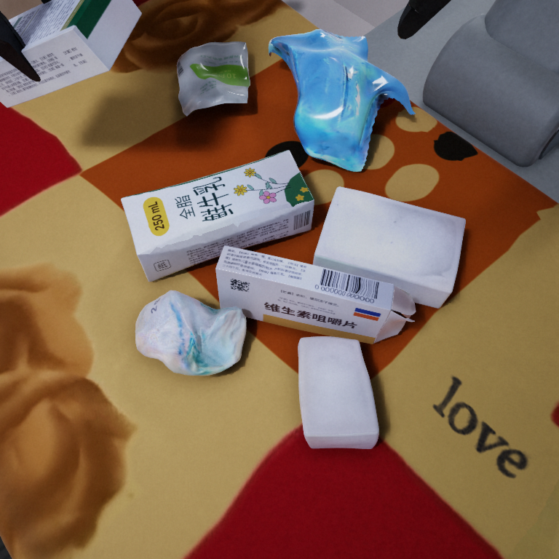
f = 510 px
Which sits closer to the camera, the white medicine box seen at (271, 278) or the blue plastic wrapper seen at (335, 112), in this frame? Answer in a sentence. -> Comparing how far the white medicine box seen at (271, 278) and the blue plastic wrapper seen at (335, 112) are from the camera, the nearer is the white medicine box.
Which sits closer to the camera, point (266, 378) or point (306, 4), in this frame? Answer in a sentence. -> Comparing how far point (266, 378) and point (306, 4) are from the camera, the nearer is point (266, 378).
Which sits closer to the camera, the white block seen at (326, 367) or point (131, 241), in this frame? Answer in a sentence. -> Comparing how far the white block seen at (326, 367) and point (131, 241) are from the camera, the nearer is the white block seen at (326, 367).
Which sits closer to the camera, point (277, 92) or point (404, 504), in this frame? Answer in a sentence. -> Comparing how far point (277, 92) and point (404, 504) are from the camera, the nearer is point (404, 504).
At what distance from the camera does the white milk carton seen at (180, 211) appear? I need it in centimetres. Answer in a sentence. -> The white milk carton seen at (180, 211) appears at a camera distance of 33.8 cm.
